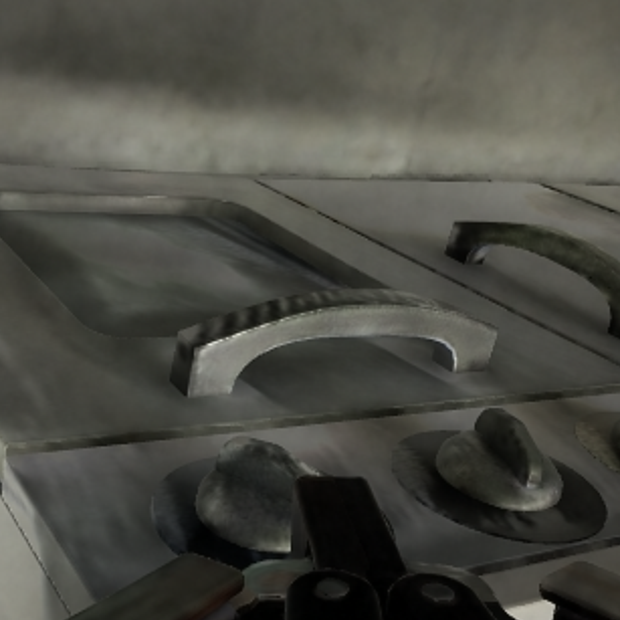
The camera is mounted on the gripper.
Looking at the picture, what's the actual width of the toy oven knob seen at (493, 469)? Tell me briefly.
Something like 2.3 centimeters.
Estimate the distance from the camera to the toy oven knob seen at (493, 469). Tell me briefly.
Estimated at 26.5 centimeters.
